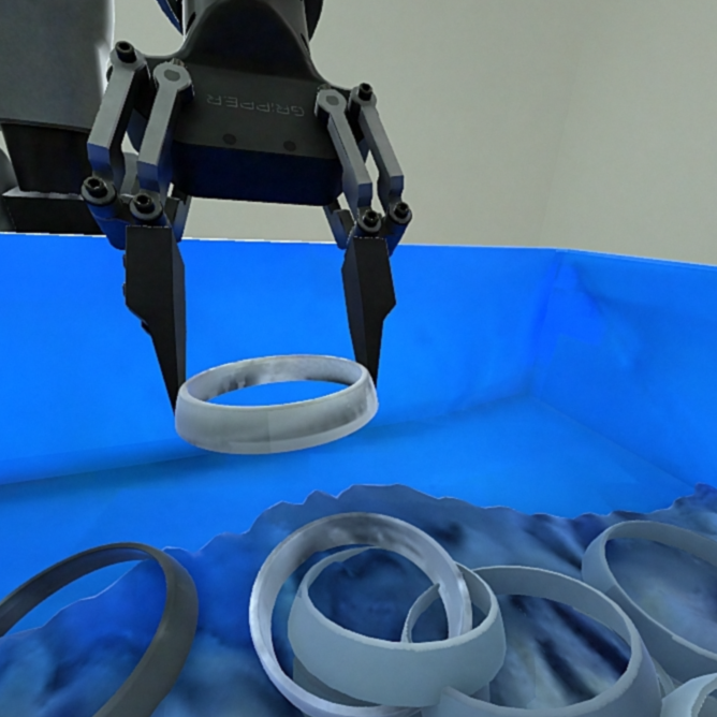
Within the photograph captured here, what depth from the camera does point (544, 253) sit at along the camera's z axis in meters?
0.272

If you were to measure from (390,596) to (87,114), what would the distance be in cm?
83.5

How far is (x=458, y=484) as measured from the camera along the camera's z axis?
0.199m

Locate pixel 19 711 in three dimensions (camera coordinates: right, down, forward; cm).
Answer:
(-7.8, 8.3, 8.0)

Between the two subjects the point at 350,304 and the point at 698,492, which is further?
the point at 698,492

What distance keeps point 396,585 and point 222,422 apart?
0.261ft

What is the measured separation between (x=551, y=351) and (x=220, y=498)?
251mm

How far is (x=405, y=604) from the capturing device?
0.111m

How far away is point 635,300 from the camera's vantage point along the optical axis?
0.228 metres

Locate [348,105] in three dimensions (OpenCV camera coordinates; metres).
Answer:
(-0.004, -0.093, 0.152)

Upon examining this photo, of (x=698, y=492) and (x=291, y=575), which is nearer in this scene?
(x=291, y=575)

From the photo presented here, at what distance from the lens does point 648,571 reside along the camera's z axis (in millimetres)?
137

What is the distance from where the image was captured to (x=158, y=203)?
4.76 inches

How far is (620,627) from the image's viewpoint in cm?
9.2

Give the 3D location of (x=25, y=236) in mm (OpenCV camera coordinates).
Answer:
(-146, -51, 173)

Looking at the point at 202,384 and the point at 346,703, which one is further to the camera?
the point at 202,384

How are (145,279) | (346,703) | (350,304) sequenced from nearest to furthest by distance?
(346,703) < (145,279) < (350,304)

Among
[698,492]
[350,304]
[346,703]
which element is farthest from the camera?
[698,492]

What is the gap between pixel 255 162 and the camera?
0.459 ft

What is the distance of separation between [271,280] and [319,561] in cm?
14.0

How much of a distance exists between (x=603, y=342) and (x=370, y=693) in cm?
24.8

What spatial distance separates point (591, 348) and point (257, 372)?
0.745 feet

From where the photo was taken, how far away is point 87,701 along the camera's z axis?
83 mm
